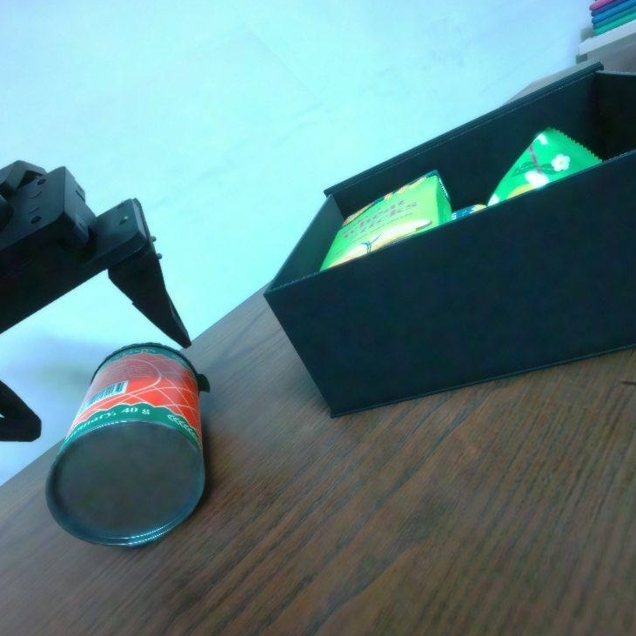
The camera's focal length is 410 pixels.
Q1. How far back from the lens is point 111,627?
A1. 17.3 cm

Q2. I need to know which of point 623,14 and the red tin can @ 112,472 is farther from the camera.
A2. point 623,14

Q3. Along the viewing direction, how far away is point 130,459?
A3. 19.1 cm

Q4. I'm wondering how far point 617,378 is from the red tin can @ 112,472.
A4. 21.7 cm

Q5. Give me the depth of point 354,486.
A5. 17.6 cm

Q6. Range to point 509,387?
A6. 18.2 cm

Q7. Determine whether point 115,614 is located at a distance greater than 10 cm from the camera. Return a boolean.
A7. true

